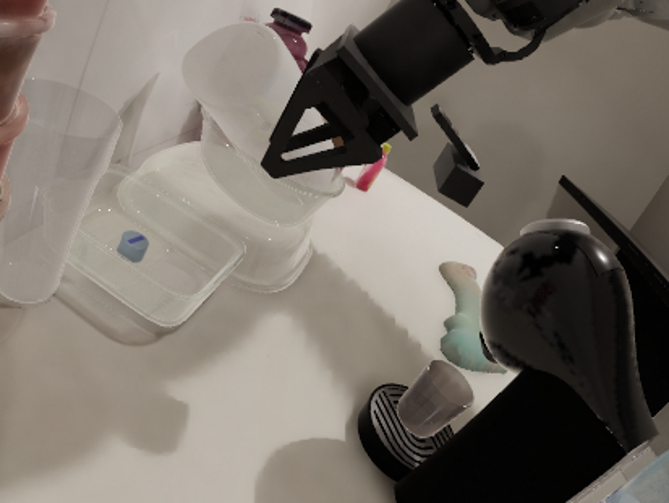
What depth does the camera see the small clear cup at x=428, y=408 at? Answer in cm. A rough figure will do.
approx. 40 centimetres

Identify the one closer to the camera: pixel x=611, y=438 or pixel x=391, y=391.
pixel x=611, y=438

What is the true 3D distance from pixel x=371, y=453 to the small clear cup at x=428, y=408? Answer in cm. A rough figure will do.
approx. 6 centimetres

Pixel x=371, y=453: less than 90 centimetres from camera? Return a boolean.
true

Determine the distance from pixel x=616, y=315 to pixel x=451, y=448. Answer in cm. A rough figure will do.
approx. 16 centimetres

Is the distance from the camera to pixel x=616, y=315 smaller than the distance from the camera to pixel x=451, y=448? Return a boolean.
true

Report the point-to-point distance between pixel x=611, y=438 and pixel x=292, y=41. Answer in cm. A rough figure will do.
approx. 60 centimetres

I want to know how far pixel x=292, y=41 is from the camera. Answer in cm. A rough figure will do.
approx. 63 centimetres

